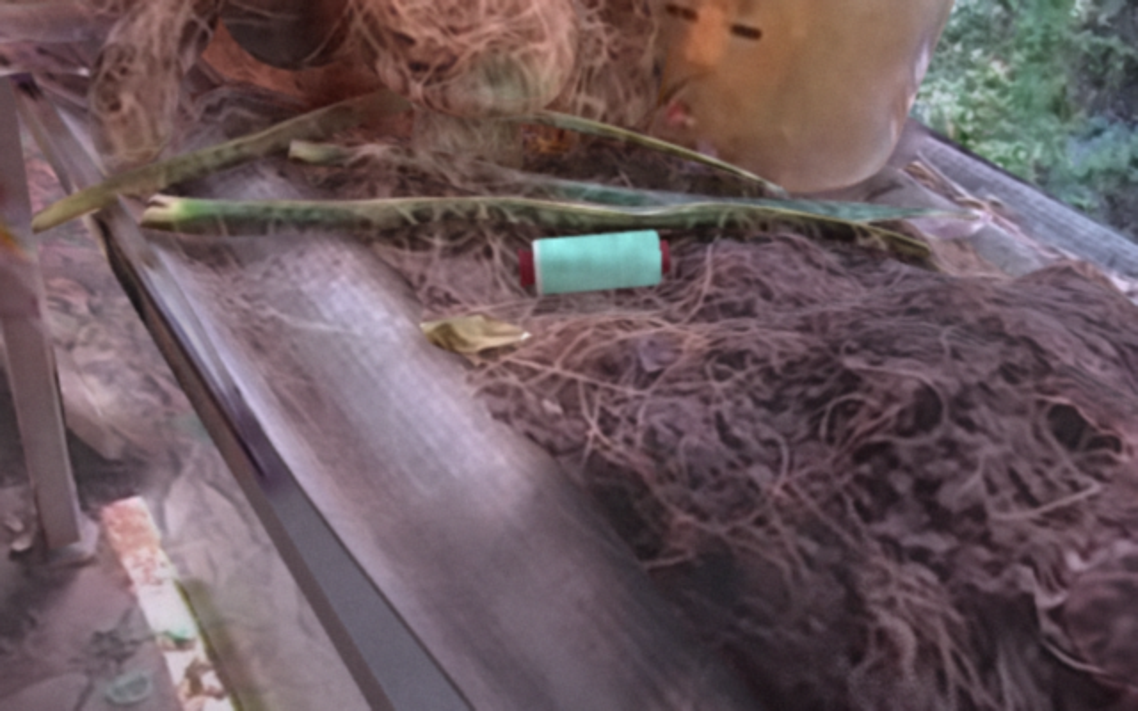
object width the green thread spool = 2.0 cm
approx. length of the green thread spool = 5.4 cm
